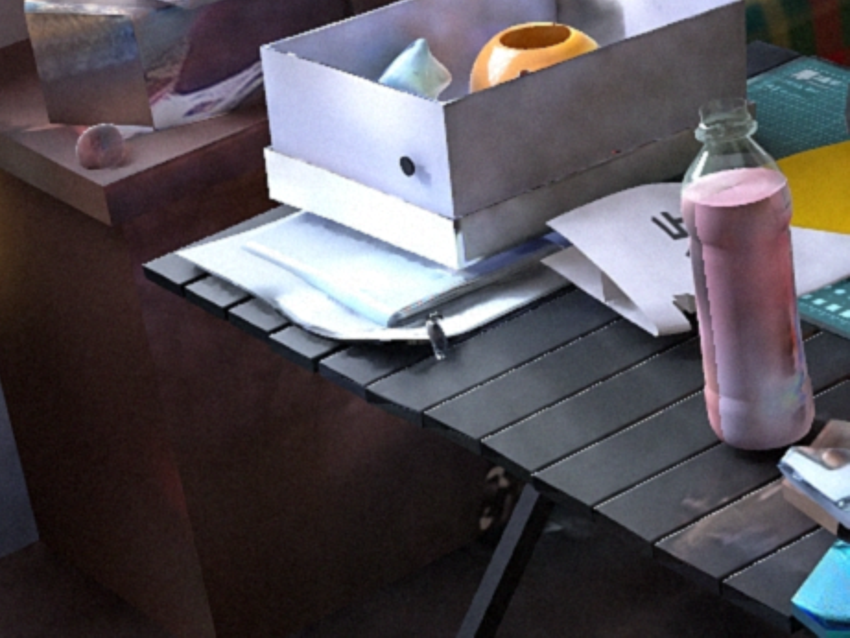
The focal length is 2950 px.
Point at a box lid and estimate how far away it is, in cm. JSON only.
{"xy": [679, 150], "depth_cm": 206.1}
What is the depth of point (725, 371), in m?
1.697
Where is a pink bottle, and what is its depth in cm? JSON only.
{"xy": [749, 192], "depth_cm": 164.8}
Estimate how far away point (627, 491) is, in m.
1.706
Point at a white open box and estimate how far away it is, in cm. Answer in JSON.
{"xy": [338, 122], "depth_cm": 202.5}
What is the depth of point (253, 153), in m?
2.330
